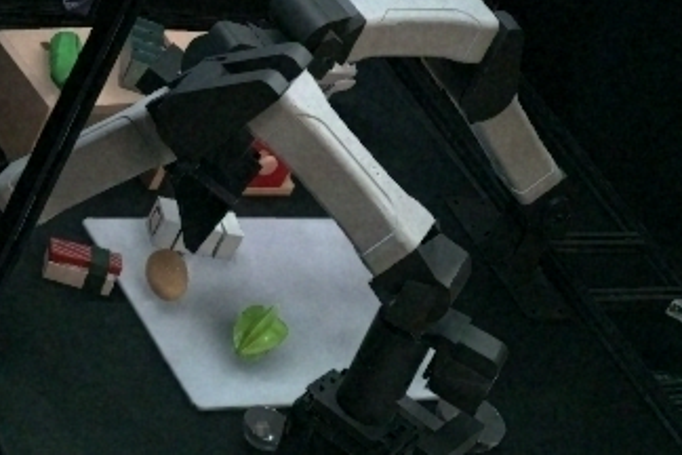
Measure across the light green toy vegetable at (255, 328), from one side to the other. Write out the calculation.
Physical size ≈ 4.9 cm
Edges: (242, 312), (271, 348)
Size in pixels = √((271 − 242)² + (348 − 312)²) = 46 px
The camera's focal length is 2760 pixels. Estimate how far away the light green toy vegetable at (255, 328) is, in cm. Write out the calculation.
Depth = focal length × physical size / size in pixels = 2760 × 4.9 / 46 = 294.0 cm
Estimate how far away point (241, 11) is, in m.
3.299
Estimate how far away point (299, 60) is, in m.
2.449
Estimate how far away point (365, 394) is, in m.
2.502
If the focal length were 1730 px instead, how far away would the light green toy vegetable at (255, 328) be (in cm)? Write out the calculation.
Depth = focal length × physical size / size in pixels = 1730 × 4.9 / 46 = 184.3 cm
